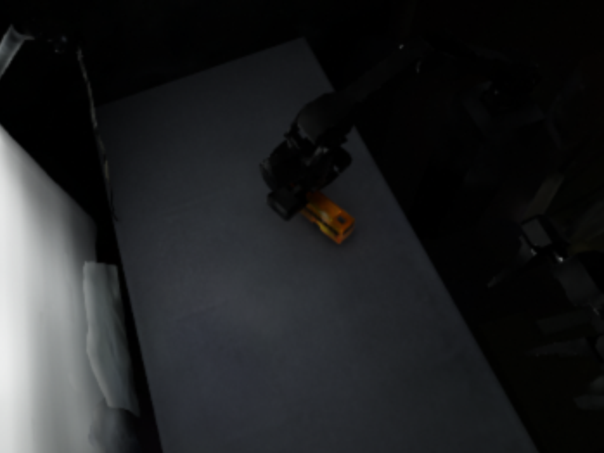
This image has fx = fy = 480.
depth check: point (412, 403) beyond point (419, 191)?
No.
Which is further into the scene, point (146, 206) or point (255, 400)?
Point (146, 206).
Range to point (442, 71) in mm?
815 millimeters.
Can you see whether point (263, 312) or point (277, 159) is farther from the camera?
Point (263, 312).
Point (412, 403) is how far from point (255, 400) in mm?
274 millimeters.
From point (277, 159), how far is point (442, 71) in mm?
297 millimeters.
